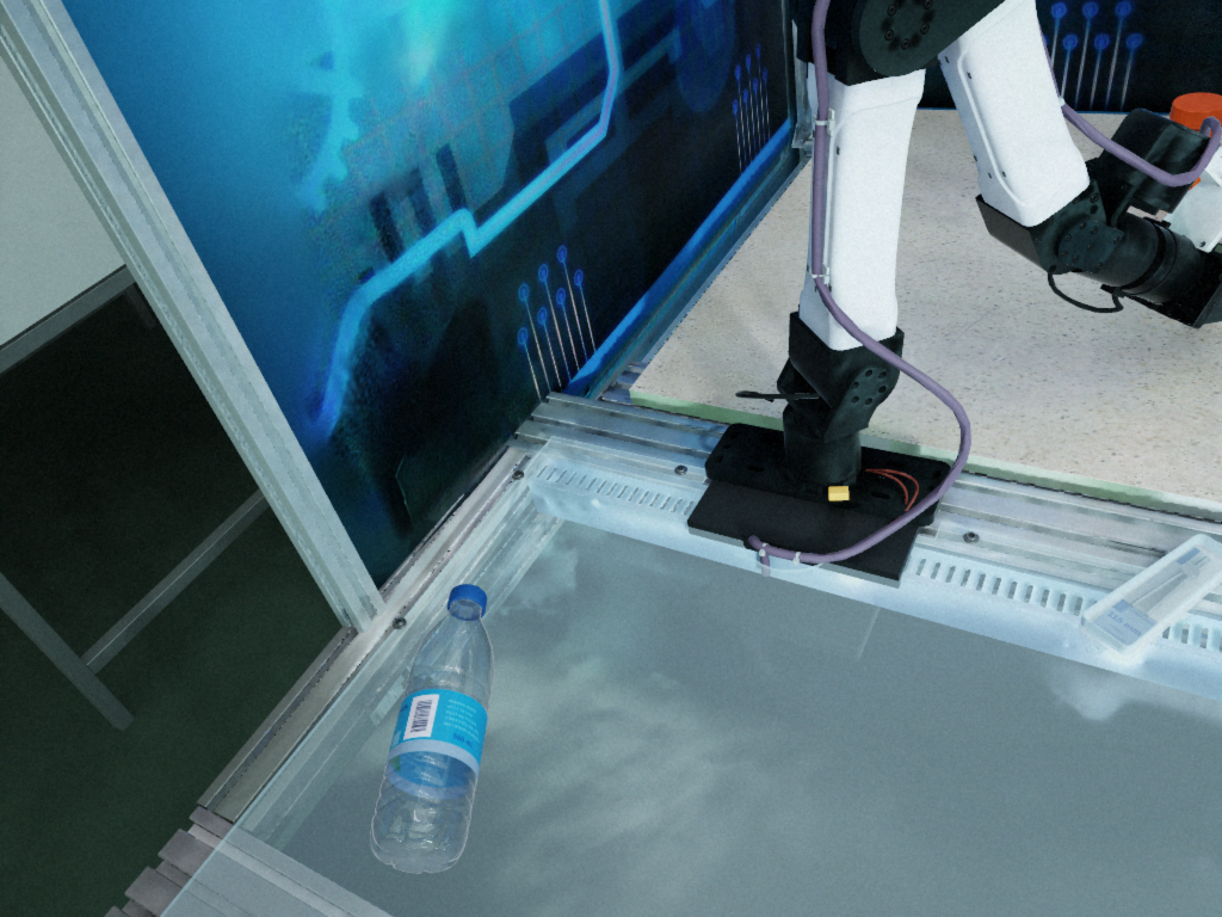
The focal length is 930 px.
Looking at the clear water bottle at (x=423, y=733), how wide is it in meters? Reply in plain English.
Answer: The estimated width of the clear water bottle at (x=423, y=733) is 0.061 meters.
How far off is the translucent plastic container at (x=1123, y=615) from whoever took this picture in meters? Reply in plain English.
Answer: The distance from the camera to the translucent plastic container at (x=1123, y=615) is 0.639 meters.
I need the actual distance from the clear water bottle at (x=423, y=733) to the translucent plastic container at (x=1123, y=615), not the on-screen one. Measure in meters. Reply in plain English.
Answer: Taking depth into account, the clear water bottle at (x=423, y=733) and the translucent plastic container at (x=1123, y=615) are 0.483 meters apart.
